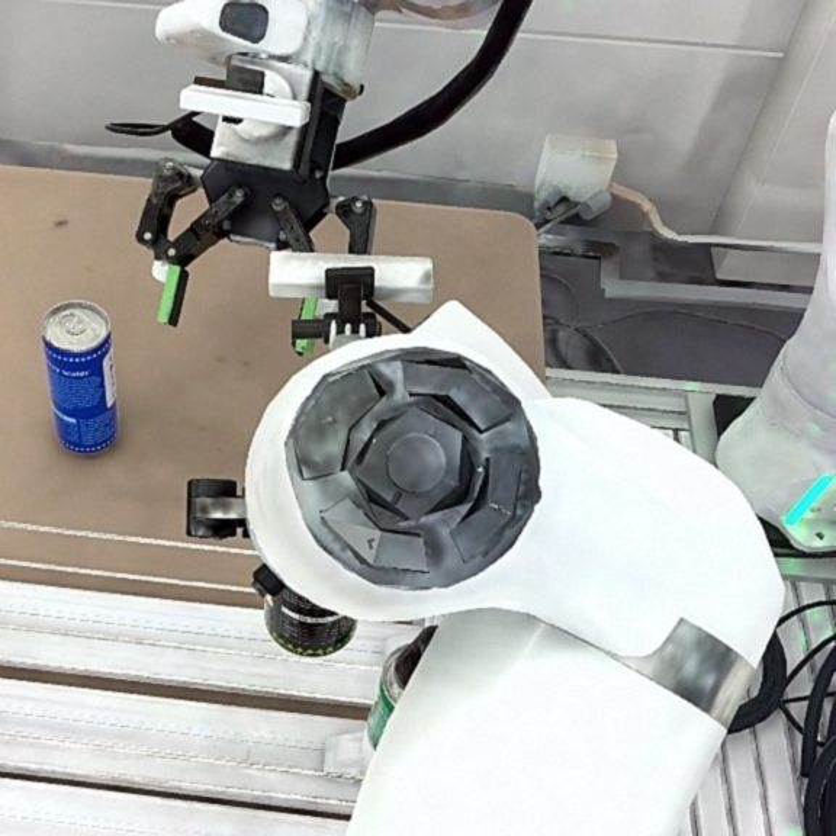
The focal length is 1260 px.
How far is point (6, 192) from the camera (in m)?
1.229
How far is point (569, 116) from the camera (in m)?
2.360
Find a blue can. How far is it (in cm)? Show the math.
Location: (87, 376)
Edges: (48, 381), (114, 373)
Size in the image = √((114 - 48)² + (381 - 373)²) = 66 px
Actual size ≈ 5.1 cm
Distance = focal length · actual size / size in the image = 1260 · 5.1 / 66 = 97.4 cm
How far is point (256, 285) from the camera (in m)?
1.165
